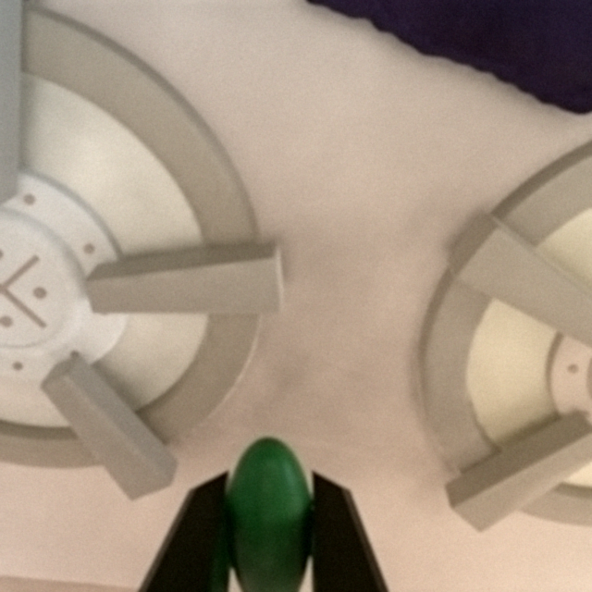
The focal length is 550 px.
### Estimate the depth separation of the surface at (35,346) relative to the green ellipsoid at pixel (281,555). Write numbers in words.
Twenty-seven millimetres.

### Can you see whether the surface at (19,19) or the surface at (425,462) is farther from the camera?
The surface at (425,462).

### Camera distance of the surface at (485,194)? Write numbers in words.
One hundred thirty-four millimetres.

